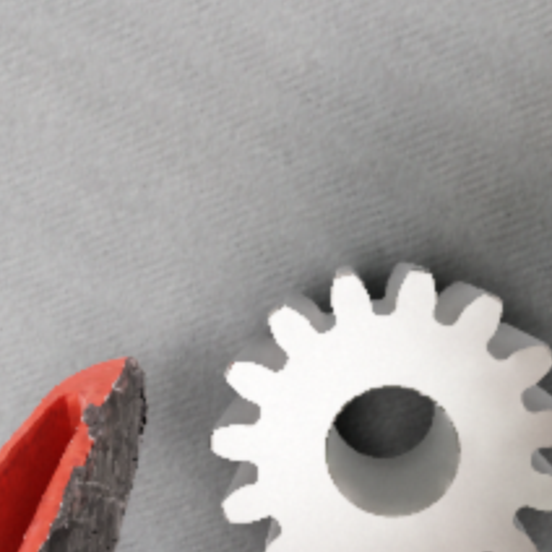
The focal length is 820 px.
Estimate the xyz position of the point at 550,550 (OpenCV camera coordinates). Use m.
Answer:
(0.040, 0.040, 0.118)

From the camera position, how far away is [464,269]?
117 millimetres

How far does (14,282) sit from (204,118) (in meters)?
0.04

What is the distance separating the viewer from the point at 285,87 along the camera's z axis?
0.12 metres

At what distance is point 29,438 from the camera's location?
0.08m

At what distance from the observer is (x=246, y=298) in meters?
0.12

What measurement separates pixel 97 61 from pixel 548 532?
0.09m

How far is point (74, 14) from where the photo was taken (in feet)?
0.40

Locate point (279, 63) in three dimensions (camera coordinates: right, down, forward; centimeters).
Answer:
(0.1, -3.0, 11.8)

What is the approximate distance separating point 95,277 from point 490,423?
0.200 feet

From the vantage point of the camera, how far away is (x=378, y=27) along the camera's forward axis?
117 mm

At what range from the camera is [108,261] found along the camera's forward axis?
122 mm

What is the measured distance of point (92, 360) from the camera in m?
0.12
